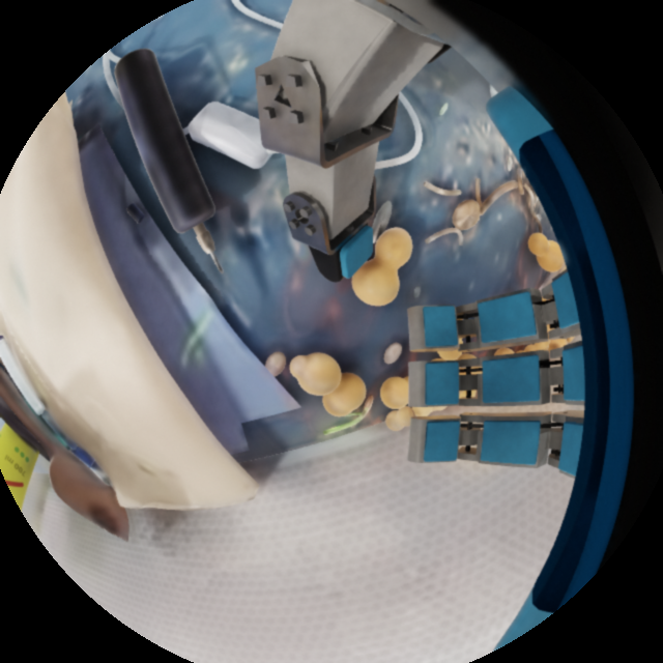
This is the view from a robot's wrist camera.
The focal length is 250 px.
- distance camera to the white charger cable at x=227, y=140: 8.1 centimeters
- point x=96, y=212 camera range: 8.3 centimeters
- depth to point x=132, y=295: 11.6 centimeters
- viewer distance to point x=584, y=282: 3.6 centimeters
- which farther point x=461, y=332 or point x=333, y=404: Point x=333, y=404
- point x=189, y=345 distance to camera: 14.4 centimeters
- point x=479, y=188 depth estimate: 12.9 centimeters
